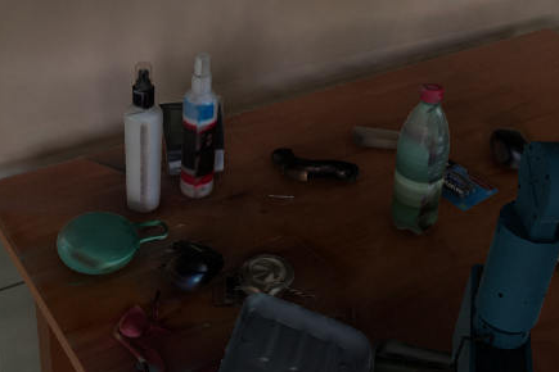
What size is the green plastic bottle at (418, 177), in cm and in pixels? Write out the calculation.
Actual size ~ 17.9 cm
Opposite edges: (411, 230), (429, 102)
Size in pixels = sqrt((429 - 411)**2 + (230 - 102)**2) = 129 px
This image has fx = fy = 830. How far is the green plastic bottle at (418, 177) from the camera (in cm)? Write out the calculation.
Distance from the camera = focal length * actual size / size in pixels = 830 * 17.9 / 129 = 115.2 cm
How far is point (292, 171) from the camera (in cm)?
120.2
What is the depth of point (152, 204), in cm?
111.4
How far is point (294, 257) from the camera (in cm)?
106.8
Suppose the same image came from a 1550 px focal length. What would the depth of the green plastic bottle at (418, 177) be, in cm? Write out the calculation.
Distance from the camera = focal length * actual size / size in pixels = 1550 * 17.9 / 129 = 215.1 cm
